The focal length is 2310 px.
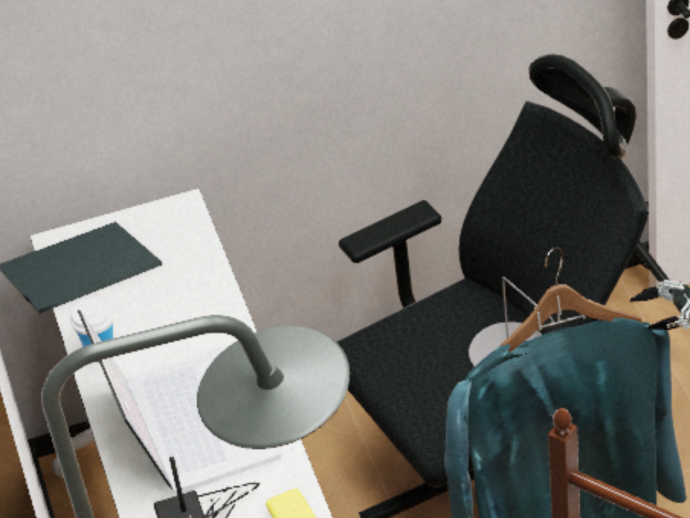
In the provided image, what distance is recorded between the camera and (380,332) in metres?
5.334

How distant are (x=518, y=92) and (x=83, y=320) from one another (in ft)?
4.565

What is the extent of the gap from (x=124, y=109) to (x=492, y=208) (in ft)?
2.822

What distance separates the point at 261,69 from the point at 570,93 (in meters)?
0.722

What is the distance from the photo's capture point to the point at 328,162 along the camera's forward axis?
5.513 meters

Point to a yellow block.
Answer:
(284, 511)

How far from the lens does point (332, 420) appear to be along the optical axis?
5801mm

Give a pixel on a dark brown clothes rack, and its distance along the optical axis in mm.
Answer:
[561,486], 3750 mm

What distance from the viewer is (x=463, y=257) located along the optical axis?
5378mm

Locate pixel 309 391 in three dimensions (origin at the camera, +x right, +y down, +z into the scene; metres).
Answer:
(-0.051, 0.187, 3.262)

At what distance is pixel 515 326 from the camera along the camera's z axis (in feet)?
17.365

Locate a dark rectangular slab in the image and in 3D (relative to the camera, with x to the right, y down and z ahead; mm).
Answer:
(40,286), at (-673, 61, 5133)

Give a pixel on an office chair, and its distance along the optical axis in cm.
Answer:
(422, 353), 527.2 cm

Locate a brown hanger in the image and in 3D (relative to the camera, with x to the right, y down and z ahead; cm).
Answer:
(571,303), at (43.9, 8.6, 447.0)

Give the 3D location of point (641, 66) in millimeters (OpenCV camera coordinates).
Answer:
(726, -470, 5648)

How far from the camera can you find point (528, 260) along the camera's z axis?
5.206m

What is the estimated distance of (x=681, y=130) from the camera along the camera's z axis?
18.484 ft

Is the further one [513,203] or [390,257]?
[390,257]

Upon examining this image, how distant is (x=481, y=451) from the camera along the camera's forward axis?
4.638 meters

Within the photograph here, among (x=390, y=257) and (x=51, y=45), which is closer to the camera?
(x=51, y=45)

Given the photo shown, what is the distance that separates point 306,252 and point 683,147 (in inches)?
37.89

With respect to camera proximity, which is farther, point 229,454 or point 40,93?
point 40,93
